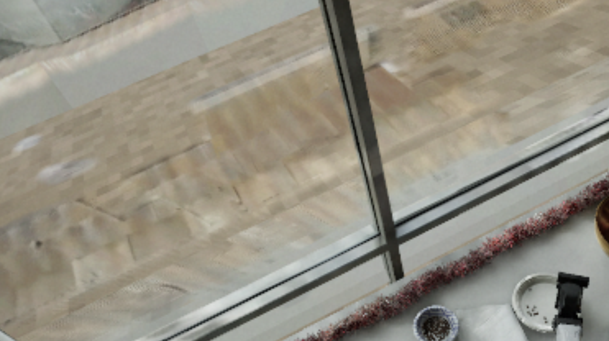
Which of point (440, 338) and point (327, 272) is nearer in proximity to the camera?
point (440, 338)

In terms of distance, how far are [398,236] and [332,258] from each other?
25.3 centimetres

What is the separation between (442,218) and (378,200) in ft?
1.160

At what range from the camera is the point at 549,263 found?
1942 mm

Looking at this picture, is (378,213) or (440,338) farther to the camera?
(378,213)

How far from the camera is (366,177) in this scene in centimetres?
190.3

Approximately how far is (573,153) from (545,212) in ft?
0.950

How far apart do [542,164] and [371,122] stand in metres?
0.881

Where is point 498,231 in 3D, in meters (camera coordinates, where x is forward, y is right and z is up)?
(2.079, 0.716, -0.225)

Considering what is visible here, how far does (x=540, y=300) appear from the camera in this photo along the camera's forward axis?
1.853m

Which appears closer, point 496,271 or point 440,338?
point 440,338

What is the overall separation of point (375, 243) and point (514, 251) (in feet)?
1.659

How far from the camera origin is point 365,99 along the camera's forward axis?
1.607 metres

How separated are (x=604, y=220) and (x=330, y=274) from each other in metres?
0.995

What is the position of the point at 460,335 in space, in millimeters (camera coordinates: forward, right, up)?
(1842, 512, -542)

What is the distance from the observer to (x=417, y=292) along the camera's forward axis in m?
1.963

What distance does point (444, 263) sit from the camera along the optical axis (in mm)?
2047

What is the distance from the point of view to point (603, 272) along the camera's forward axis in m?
1.865

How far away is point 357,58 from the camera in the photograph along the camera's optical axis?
4.950 feet

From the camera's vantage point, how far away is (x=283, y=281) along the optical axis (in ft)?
6.867

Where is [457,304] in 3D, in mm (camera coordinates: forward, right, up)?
(1926, 522, -457)
